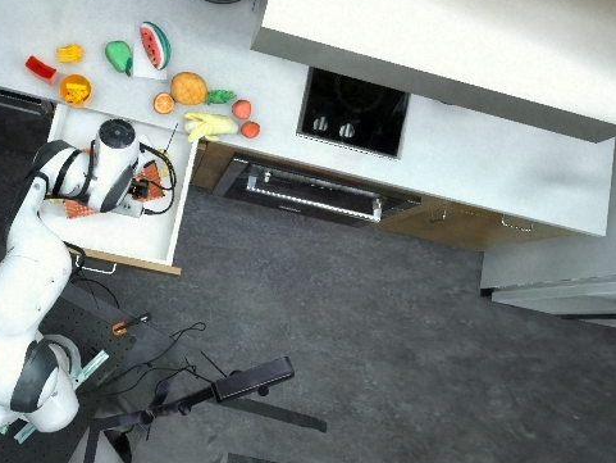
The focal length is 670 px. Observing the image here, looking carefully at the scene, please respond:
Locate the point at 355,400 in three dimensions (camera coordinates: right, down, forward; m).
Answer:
(0.187, 0.675, 2.716)

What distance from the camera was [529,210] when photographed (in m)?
2.01

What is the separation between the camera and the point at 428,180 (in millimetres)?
1944

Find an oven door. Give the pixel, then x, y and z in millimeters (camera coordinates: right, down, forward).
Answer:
[279, 195], at (-91, -115, 2129)

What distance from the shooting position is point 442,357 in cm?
283.1

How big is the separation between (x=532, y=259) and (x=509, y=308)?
0.44m

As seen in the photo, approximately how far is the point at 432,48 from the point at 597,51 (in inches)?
12.31

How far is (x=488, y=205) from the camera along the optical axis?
1.98 metres

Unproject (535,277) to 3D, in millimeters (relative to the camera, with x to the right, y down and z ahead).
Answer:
(831, 166, 2502)

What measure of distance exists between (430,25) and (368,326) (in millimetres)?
1742

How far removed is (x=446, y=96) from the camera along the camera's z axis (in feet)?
4.34

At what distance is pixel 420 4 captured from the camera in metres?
1.18

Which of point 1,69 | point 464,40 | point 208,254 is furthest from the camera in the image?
point 208,254

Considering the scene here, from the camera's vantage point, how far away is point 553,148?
2061mm

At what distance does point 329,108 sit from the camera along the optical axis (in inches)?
74.33

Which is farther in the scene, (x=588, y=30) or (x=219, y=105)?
(x=219, y=105)

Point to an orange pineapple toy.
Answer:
(191, 90)

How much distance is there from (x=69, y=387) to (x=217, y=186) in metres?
1.11

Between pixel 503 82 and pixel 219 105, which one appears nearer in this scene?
pixel 503 82
